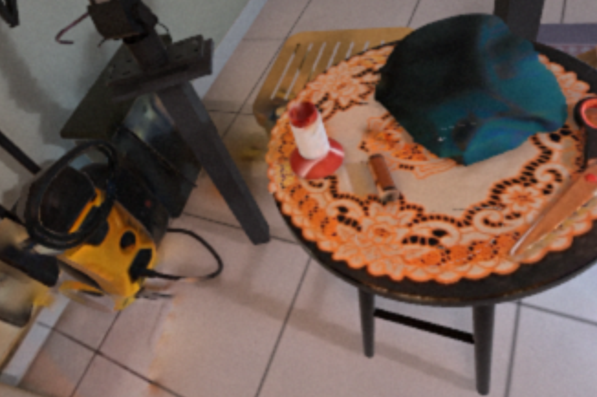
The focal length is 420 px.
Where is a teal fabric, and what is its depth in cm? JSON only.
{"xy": [484, 107], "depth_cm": 52.4}
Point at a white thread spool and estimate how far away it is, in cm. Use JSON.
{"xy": [310, 128], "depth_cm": 50.7}
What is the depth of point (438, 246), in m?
0.444
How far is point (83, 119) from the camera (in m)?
1.205
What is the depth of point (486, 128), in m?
0.504
